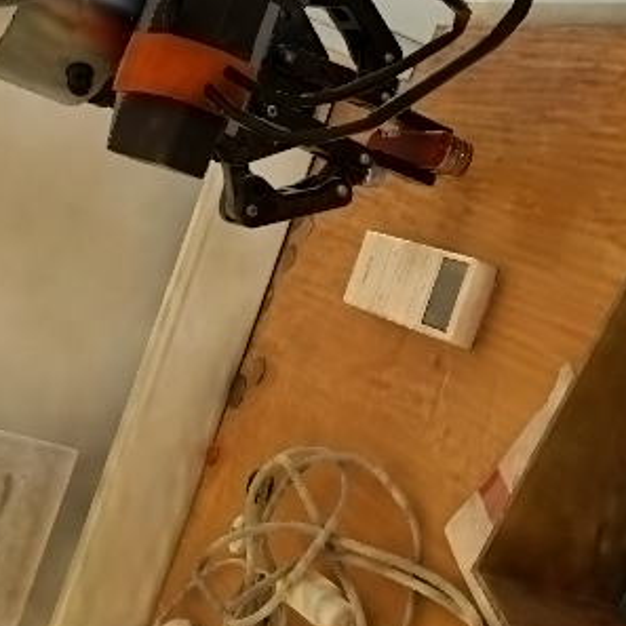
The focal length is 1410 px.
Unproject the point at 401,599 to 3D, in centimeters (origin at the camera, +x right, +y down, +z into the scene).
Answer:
(4.2, 13.6, 66.3)

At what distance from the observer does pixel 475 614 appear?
1.912 feet

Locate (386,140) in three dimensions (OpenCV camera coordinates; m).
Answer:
(0.038, -0.089, 0.723)

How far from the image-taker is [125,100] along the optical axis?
0.551 metres

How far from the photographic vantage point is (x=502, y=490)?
603mm

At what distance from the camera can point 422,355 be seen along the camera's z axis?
2.341 ft

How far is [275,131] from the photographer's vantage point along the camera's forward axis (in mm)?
514

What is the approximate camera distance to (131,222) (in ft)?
2.941

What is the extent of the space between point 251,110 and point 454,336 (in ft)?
0.464

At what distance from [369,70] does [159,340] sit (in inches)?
11.52

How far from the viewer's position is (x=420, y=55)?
49.0 cm

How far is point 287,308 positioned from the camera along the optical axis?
88.4 centimetres

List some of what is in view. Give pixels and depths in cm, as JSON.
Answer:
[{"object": "red penknife", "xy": [437, 161], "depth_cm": 66.8}, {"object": "white remote control", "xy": [409, 281], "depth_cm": 71.6}]
